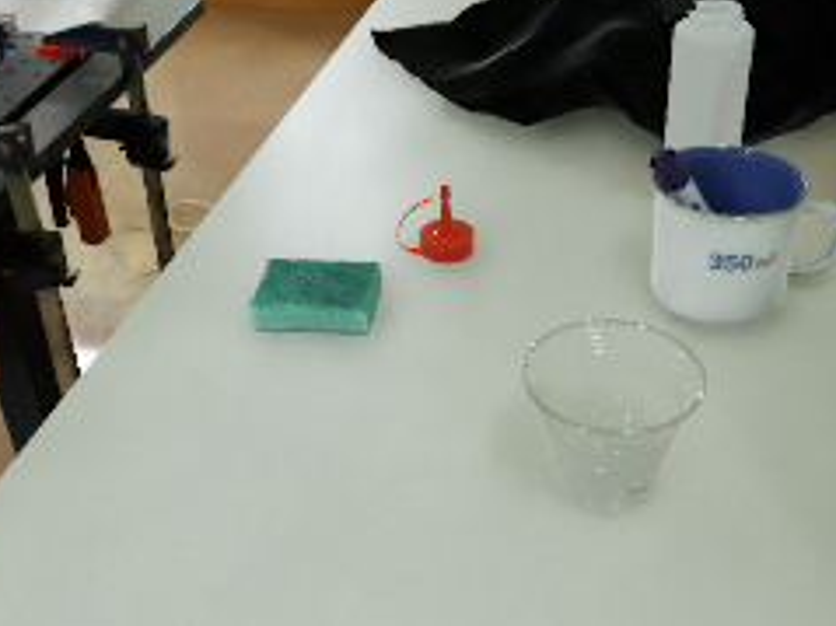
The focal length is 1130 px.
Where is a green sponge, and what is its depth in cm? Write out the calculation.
Position in the image: (292, 309)
Opposite edges: (255, 293), (377, 298)
Size in the image = √((377 − 255)² + (298 − 293)²) = 122 px
Real size ≈ 8.3 cm
Distance = focal length × real size / size in the image = 1130 × 8.3 / 122 = 76.9 cm
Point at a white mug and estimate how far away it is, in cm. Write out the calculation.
Position in the image: (708, 274)
Opposite edges: (750, 147), (750, 321)
Size in the image = 321 − 147 = 174 px
Real size ≈ 11.9 cm
Distance = focal length × real size / size in the image = 1130 × 11.9 / 174 = 77.3 cm
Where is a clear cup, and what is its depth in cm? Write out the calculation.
Position in the image: (617, 421)
Opposite edges: (559, 481), (642, 322)
Size in the image = √((642 − 559)² + (481 − 322)²) = 179 px
Real size ≈ 9.9 cm
Distance = focal length × real size / size in the image = 1130 × 9.9 / 179 = 62.5 cm
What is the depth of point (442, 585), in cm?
57.3
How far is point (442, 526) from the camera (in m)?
0.607
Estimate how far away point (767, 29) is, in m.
0.947
